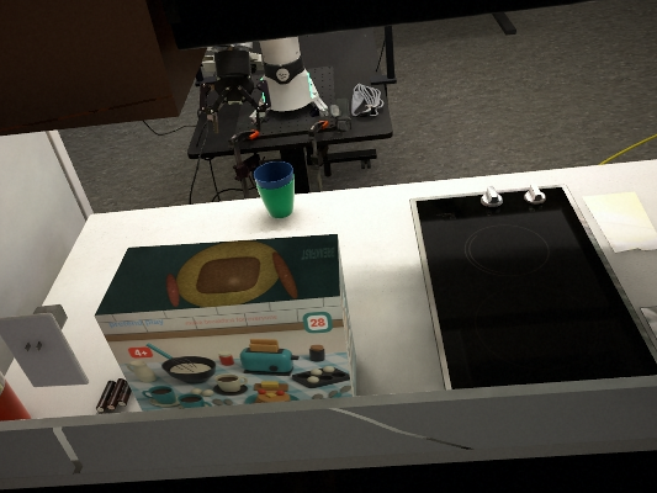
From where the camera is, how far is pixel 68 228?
4.500 ft

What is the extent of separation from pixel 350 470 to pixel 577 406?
112.4 cm

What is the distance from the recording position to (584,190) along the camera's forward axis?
1190 millimetres

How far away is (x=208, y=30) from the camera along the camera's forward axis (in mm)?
458

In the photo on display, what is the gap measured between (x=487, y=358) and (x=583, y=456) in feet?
0.76

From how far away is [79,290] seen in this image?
1124 mm

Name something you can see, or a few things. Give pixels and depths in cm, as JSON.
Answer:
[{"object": "green cup", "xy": [274, 197], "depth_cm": 118.5}, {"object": "tied grey cable", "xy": [359, 99], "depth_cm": 191.9}, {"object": "white paper", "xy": [632, 224], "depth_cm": 108.8}]

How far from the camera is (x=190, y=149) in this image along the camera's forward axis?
1.80m

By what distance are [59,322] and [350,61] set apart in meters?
1.73

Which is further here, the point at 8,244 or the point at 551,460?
the point at 8,244

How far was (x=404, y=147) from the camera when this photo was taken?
10.324 ft

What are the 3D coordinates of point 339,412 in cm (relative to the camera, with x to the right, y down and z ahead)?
(1.3, 20.0, 73.5)

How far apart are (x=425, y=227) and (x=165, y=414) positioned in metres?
0.60

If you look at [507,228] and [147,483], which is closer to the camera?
[147,483]

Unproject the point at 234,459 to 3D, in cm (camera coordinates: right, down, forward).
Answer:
(-12.3, 27.9, 79.6)

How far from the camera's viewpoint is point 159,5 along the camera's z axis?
0.47 metres

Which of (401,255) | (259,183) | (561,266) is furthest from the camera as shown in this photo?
(259,183)

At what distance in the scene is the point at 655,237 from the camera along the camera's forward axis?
1.06m
